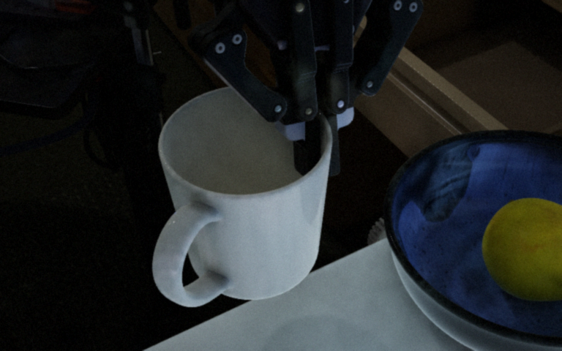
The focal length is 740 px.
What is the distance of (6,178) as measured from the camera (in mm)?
1771

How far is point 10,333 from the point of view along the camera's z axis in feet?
4.65

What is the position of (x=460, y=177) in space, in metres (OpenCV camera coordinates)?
(0.130, 0.001, 0.537)

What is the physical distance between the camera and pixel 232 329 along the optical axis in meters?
0.49

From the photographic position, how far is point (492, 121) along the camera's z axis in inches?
31.34

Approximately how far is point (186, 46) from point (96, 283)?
0.75 m

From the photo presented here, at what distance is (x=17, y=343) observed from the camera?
4.597ft

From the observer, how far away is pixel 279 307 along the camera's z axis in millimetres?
501

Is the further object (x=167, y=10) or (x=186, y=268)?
(x=167, y=10)

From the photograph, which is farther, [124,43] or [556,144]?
[124,43]

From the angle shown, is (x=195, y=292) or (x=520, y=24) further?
(x=520, y=24)

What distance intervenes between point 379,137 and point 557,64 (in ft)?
1.29

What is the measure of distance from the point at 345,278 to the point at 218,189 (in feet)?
0.38

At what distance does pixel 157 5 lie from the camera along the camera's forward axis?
6.901 feet

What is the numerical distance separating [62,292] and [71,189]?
30.2 cm

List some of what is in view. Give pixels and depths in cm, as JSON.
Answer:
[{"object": "white mug", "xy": [238, 162], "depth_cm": 46.1}]

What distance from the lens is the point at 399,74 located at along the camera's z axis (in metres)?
0.93

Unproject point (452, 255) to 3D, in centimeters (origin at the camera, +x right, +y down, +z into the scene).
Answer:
(11.8, 5.5, 51.0)
